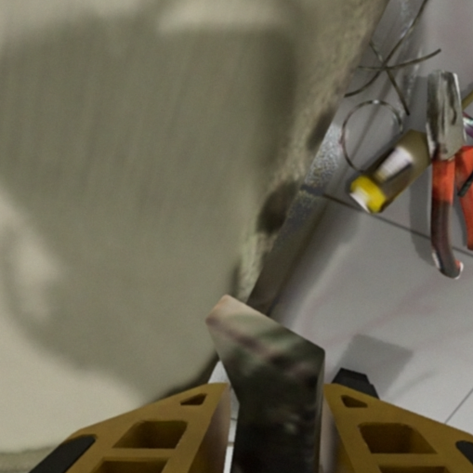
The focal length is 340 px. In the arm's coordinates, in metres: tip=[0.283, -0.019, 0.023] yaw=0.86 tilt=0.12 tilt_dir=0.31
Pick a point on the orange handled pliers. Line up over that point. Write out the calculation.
Orange handled pliers: at (453, 140)
Where the gripper would land: (257, 268)
Error right in the image ≈ 0.174 m
Error up in the image ≈ 0.031 m
Image right, in the arm's axes = (cos(yaw), sin(yaw)) = (cos(0.86), sin(0.86)) = (0.652, 0.758)
Image up, in the arm's axes = (-sin(yaw), cos(yaw)) = (-0.758, 0.652)
Move = error right * image right + error up * image up = 0.174 * (0.652, 0.758) + 0.031 * (-0.758, 0.652) = (0.090, 0.152) m
New position = tip + move = (0.283, -0.019) + (0.090, 0.152) = (0.373, 0.133) m
Length of the move = sqrt(0.090^2 + 0.152^2) = 0.177 m
Lined up to begin with (within 0.02 m)? 0.177 >= 0.02, so no
